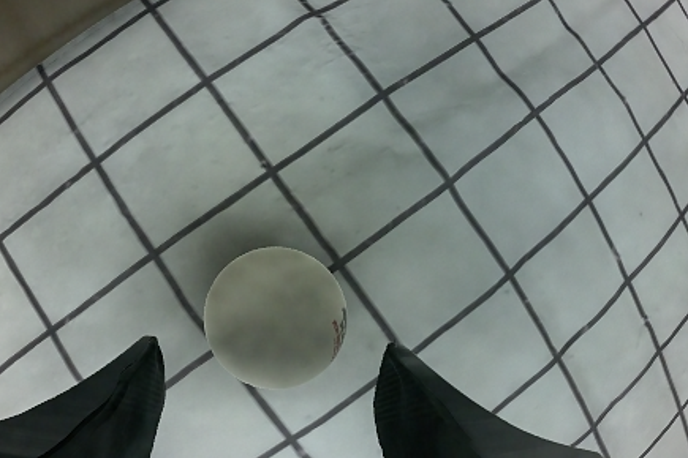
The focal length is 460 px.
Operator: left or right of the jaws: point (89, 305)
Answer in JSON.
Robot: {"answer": "left"}
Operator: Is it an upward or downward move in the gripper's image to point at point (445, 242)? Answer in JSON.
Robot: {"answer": "up"}
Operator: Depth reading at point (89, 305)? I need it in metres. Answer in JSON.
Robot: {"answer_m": 0.148}
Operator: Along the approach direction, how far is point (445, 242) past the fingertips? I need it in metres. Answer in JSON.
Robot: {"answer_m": 0.039}
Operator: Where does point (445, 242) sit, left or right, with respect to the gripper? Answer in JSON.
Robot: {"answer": "right"}
